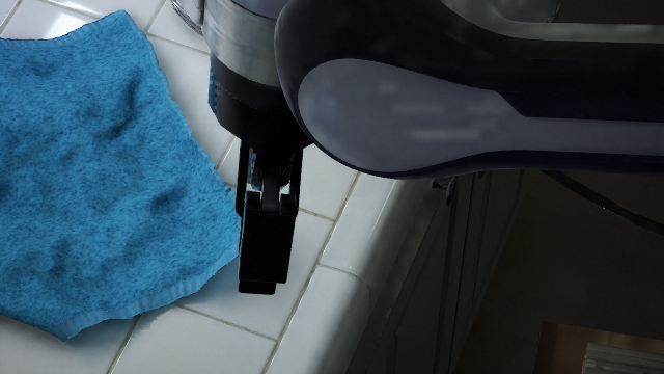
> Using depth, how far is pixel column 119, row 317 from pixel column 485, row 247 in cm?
roughly 86 cm
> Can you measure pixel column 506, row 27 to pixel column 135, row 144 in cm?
roughly 65 cm
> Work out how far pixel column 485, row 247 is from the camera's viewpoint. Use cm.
roughly 196 cm
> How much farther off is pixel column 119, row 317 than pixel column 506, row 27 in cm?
roughly 53 cm
